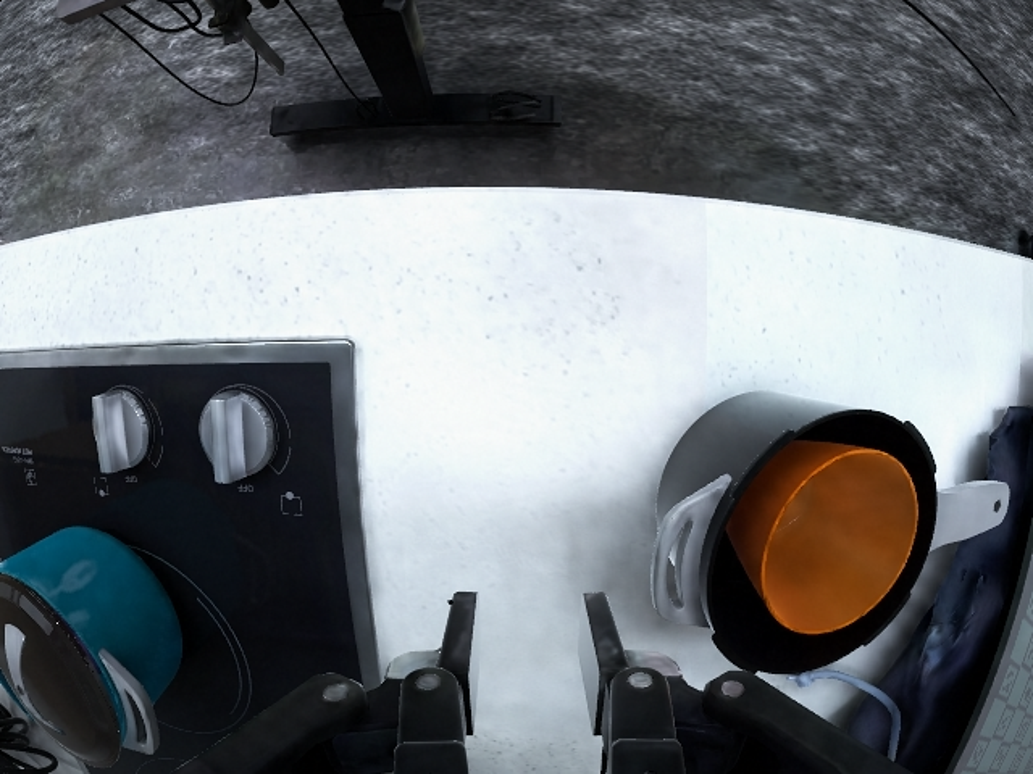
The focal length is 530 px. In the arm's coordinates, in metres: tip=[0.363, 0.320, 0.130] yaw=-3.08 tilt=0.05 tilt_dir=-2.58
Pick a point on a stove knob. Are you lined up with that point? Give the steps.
Stove knob: pixel (115, 411)
Going straight down, the gripper lands at: (515, 497)
Offset right in the image ≈ -0.203 m
Offset up in the image ≈ 0.044 m
Image right, in the arm's axes = (cos(yaw), sin(yaw)) = (cos(-3.08), sin(-3.08)) = (-0.998, -0.062)
Image up, in the arm's axes = (-sin(yaw), cos(yaw)) = (0.062, -0.998)
Move = offset right × image right + offset up × image up = -0.203 × (-0.998, -0.062) + 0.044 × (0.062, -0.998) = (0.205, -0.031) m
Goal = tip + move = (0.363, 0.320) + (0.205, -0.031) = (0.568, 0.289) m
Distance to move = √(0.205² + (-0.031)²) = 0.207 m
Lined up (within 0.02 m)? 0.207 ≥ 0.02, so no
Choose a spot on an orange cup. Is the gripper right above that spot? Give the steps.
Orange cup: pixel (820, 495)
Going straight down, the gripper lands at: (515, 497)
Offset right in the image ≈ 0.151 m
Offset up in the image ≈ -0.001 m
Image right, in the arm's axes = (cos(yaw), sin(yaw)) = (cos(-3.08), sin(-3.08)) = (-0.998, -0.062)
Image up, in the arm's axes = (-sin(yaw), cos(yaw)) = (0.062, -0.998)
Move = offset right × image right + offset up × image up = 0.151 × (-0.998, -0.062) + (-0.001) × (0.062, -0.998) = (-0.151, -0.008) m
Goal = tip + move = (0.363, 0.320) + (-0.151, -0.008) = (0.212, 0.312) m
Distance to move = √((-0.151)² + (-0.008)²) = 0.151 m
Lined up (within 0.02 m)? 0.151 ≥ 0.02, so no
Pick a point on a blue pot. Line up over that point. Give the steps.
Blue pot: pixel (75, 579)
Going straight down, the gripper lands at: (515, 497)
Offset right in the image ≈ -0.211 m
Offset up in the image ≈ -0.030 m
Image right, in the arm's axes = (cos(yaw), sin(yaw)) = (cos(-3.08), sin(-3.08)) = (-0.998, -0.062)
Image up, in the arm's axes = (-sin(yaw), cos(yaw)) = (0.062, -0.998)
Move = offset right × image right + offset up × image up = -0.211 × (-0.998, -0.062) + (-0.030) × (0.062, -0.998) = (0.209, 0.043) m
Goal = tip + move = (0.363, 0.320) + (0.209, 0.043) = (0.572, 0.363) m
Distance to move = √(0.209² + 0.043²) = 0.213 m
Lined up before moving (within 0.02 m)? 0.213 ≥ 0.02, so no
